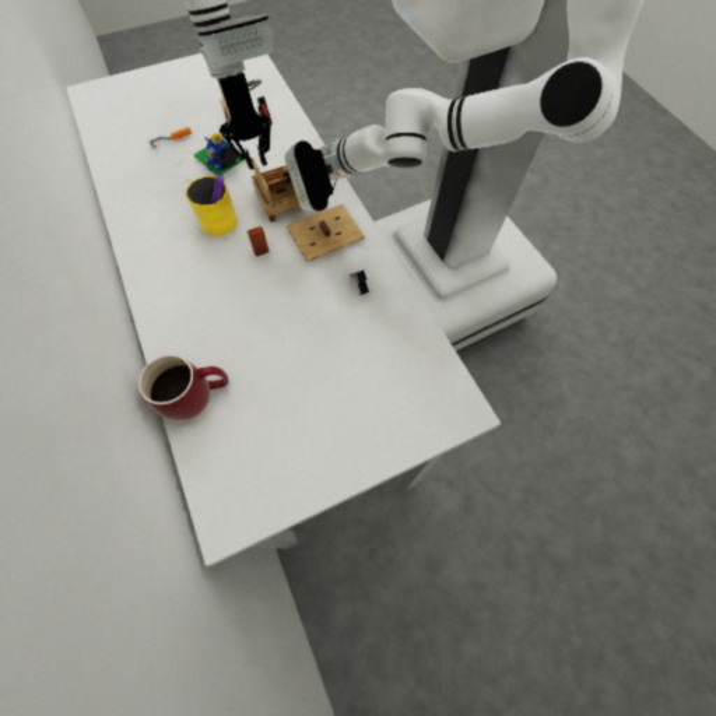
Input: camera-to-lid at (340, 230) minus camera-to-red cup at (181, 397) (cm)?
Output: 22.8 centimetres
Input: camera-to-motor at (224, 150) minus camera-to-pixel (141, 529) (cm)?
Output: 39.1 centimetres
Input: camera-to-pixel (127, 94) minus camera-to-pot at (202, 195) (cm)?
Output: 19.4 centimetres
Input: camera-to-pixel (586, 285) minus camera-to-pixel (395, 164) (cm)?
Output: 112.7 centimetres
Input: Is pixel (86, 188) or is pixel (460, 715) the farther one from the camera?
Output: pixel (460, 715)
Input: What's the range from the camera to pixel (582, 599) (cm)?
Output: 123.6 centimetres
Input: Determine the distance from the red cup at (181, 397) to the pot at (202, 195). Measure in cm.
Output: 43.6 centimetres
